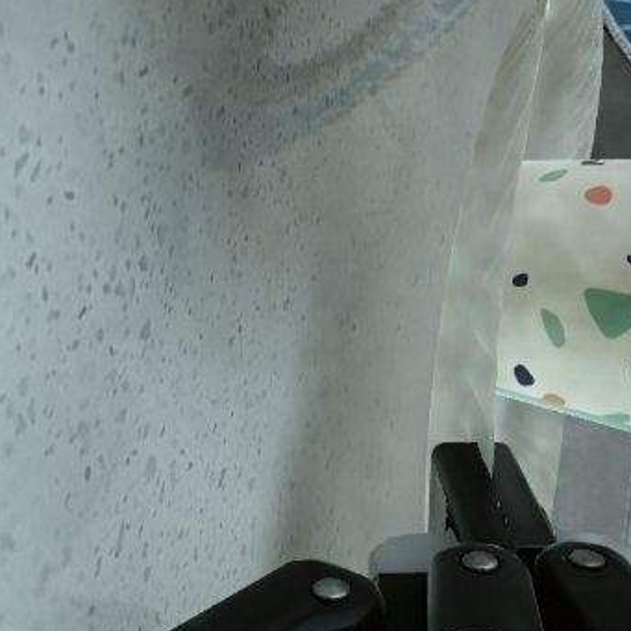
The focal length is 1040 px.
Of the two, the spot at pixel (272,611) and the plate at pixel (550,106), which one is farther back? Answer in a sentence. Comparing the spot at pixel (272,611) with the plate at pixel (550,106), the object at greater depth is the plate at pixel (550,106).
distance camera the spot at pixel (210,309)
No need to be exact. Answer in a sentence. The camera is separated from the spot at pixel (210,309) by 25cm.
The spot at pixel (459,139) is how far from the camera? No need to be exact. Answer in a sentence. The spot at pixel (459,139) is at a depth of 53cm.
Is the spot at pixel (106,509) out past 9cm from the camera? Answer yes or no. yes
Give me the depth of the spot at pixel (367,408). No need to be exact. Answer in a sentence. The spot at pixel (367,408) sits 41cm from the camera.
